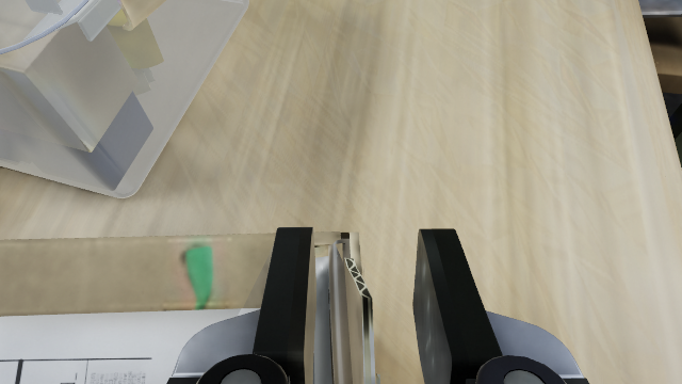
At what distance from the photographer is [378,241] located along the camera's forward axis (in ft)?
0.881

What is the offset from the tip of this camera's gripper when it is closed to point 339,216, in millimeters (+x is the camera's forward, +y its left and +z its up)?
(172, 6, 3)

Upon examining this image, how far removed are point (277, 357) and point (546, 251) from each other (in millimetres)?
229

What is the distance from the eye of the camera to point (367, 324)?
0.119 meters

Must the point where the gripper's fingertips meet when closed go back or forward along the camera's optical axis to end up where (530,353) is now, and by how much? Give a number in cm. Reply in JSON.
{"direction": "back", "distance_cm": 3.3}

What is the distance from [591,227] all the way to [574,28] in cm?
16.8

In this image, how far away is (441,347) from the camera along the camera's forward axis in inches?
2.98

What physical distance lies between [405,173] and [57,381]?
0.674ft

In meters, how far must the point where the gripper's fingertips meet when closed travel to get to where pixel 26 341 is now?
0.110

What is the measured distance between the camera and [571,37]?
13.80 inches

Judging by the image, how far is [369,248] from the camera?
26.7cm

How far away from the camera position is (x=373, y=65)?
342mm

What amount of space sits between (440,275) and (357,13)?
0.325 meters

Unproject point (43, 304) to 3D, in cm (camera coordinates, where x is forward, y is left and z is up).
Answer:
(14.7, 9.1, -3.4)

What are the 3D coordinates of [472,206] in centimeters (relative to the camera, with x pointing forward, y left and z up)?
(27.9, -7.6, -0.8)

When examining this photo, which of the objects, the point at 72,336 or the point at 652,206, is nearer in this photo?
the point at 72,336

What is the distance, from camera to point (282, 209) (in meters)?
0.281

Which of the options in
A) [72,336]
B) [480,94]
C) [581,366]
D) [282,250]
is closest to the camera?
[282,250]

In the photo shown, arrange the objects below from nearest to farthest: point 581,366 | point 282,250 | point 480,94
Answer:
point 282,250
point 581,366
point 480,94

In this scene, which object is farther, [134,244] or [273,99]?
[273,99]

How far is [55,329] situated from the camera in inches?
5.70

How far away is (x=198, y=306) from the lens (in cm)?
14.5

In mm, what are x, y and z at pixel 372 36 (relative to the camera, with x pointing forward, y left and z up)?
(358, -23, 115)

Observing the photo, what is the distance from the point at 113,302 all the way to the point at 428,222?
17.5cm

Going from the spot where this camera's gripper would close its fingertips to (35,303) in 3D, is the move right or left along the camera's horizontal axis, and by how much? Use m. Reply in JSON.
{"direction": "left", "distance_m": 0.098}

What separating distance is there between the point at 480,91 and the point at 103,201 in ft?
0.817
